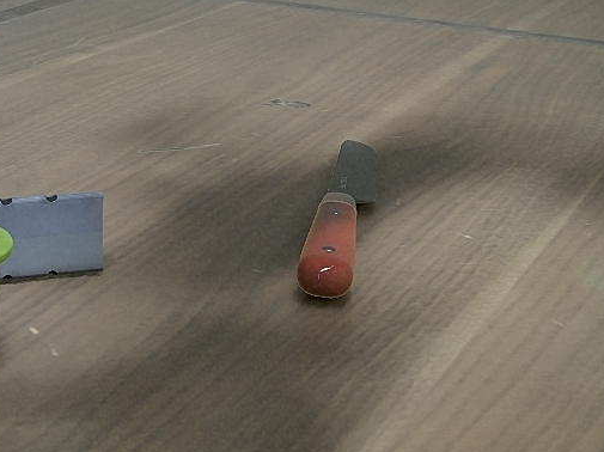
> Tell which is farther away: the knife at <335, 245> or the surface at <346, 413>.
I'd go with the knife at <335, 245>.
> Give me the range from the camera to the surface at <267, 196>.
Its depth is about 65.2 cm.
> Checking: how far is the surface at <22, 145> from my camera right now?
Maybe 69.9 cm.
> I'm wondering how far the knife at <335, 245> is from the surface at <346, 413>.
My estimate is 10.4 cm.
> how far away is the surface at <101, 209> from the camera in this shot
It's 54.6 cm away.
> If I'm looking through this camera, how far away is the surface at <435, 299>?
I'd say 55.1 cm.
